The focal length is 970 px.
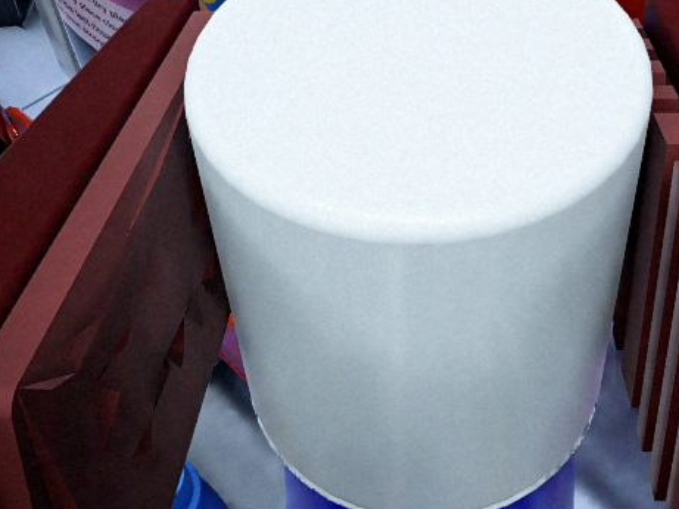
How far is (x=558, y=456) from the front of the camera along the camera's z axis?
0.071 m

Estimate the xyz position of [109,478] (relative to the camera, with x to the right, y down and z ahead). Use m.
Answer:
(-0.011, 0.011, 0.048)

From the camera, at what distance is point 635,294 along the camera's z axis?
0.062 metres

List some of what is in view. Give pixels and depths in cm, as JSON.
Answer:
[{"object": "blue bottle", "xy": [407, 399], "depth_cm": 5.9}]

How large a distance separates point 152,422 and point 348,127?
0.020m

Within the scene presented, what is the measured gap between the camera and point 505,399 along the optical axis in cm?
6.1

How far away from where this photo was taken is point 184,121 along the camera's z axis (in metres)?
0.061

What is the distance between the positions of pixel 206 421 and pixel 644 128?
28.04 inches

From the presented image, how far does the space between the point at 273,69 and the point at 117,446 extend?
2.2 centimetres

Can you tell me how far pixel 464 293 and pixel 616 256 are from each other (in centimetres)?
1.3

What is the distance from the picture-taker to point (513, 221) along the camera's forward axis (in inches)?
1.90

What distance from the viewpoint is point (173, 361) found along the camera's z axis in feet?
0.197

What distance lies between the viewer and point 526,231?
0.049 meters

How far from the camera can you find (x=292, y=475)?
0.081 meters

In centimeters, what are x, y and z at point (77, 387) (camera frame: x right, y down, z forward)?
(-1.1, 0.6, 4.3)
